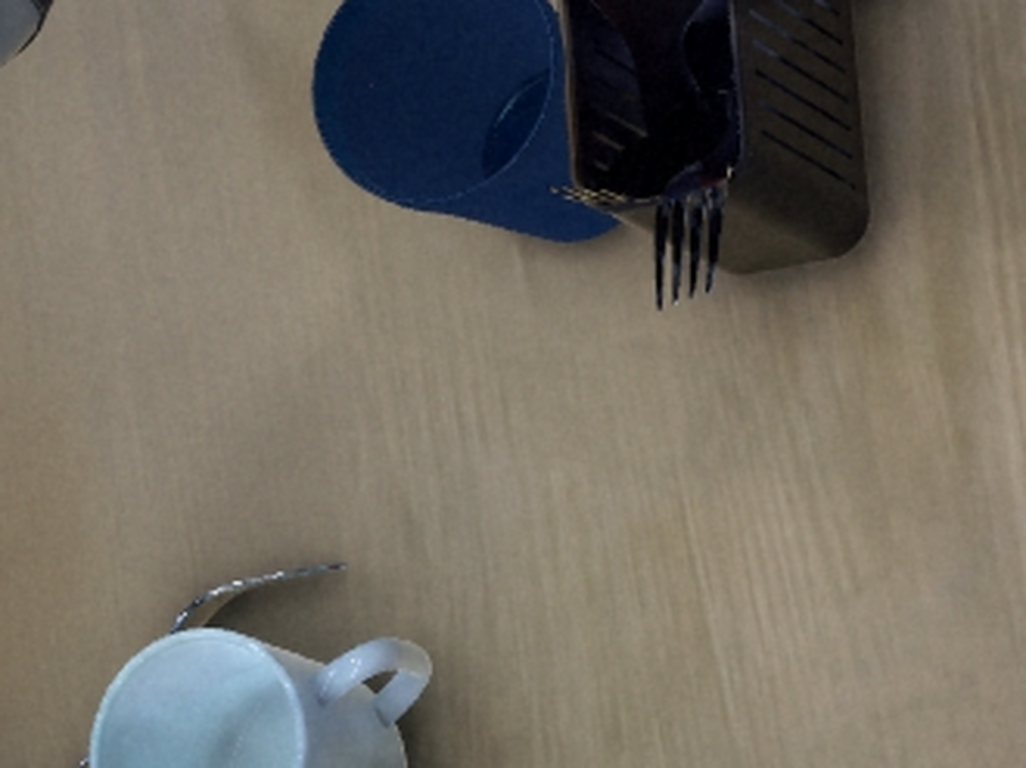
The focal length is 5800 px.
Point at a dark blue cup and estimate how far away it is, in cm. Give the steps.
Position in the image: (492, 76)
Edges: (326, 148), (565, 76)
Span in pixels = sqrt((565 - 326)**2 + (148 - 76)**2) = 250 px
Physical span ~ 8.4 cm
Depth = focal length * physical span / span in pixels = 5800 * 8.4 / 250 = 194.9 cm
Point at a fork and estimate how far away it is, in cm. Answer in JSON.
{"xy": [716, 172], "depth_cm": 180.7}
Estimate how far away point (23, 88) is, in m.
2.04
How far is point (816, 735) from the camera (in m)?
1.89
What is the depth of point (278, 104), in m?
2.01
